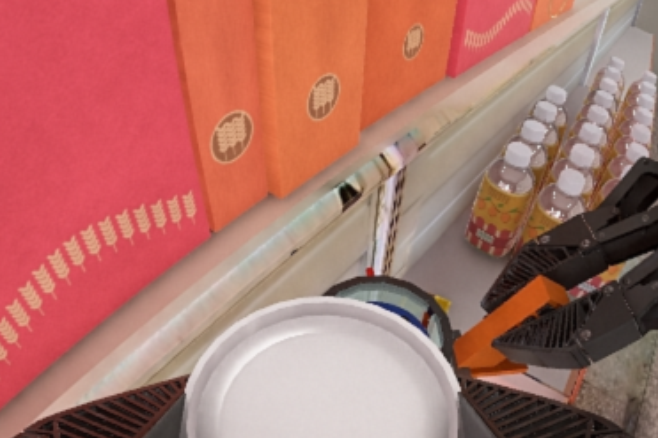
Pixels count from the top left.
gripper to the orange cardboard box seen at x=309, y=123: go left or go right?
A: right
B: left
B
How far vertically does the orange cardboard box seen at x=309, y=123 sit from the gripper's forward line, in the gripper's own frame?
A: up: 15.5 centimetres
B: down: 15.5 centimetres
A
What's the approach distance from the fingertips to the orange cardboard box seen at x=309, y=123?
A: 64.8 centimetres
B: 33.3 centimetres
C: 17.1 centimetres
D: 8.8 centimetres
B
